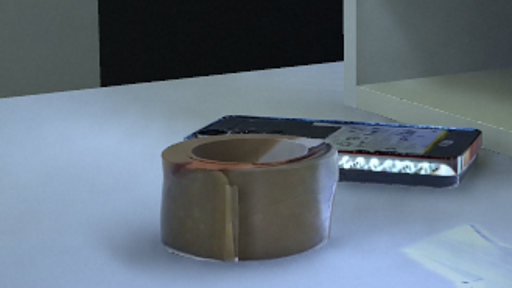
Any idea how wide the brown tape roll near 217,221 is? A rough figure will do. Write numbers in words.
Answer:
Eight centimetres.
i need the depth for the brown tape roll near 217,221
A rough figure will do. Write numbers in words.
Answer:
Sixty-four centimetres.
